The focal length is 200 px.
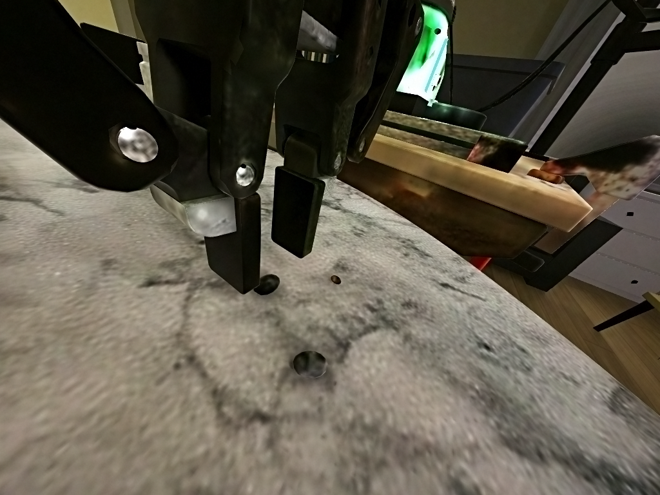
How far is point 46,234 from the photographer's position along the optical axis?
10.0 cm

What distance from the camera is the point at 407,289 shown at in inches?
4.90

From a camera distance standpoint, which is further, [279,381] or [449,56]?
[449,56]

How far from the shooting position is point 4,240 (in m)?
0.093

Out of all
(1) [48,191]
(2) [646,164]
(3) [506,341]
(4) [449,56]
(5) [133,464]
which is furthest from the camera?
(4) [449,56]

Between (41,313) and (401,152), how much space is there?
299mm

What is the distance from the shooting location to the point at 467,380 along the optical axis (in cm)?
8.5

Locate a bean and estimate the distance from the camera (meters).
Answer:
(267, 285), 0.097 meters

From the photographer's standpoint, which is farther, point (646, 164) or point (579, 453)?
point (646, 164)

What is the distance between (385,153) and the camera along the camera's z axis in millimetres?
266

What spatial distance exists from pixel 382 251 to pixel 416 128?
248mm

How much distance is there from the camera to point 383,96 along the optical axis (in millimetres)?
81

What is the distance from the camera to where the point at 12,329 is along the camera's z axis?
0.066 meters

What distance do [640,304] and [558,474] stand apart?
1.816 metres

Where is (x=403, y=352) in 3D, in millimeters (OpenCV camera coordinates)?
(33, 46, 89)

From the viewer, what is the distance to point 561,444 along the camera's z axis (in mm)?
73

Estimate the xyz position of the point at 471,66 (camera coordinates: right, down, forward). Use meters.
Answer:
(0.422, -0.541, 0.606)

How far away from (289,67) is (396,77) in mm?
67
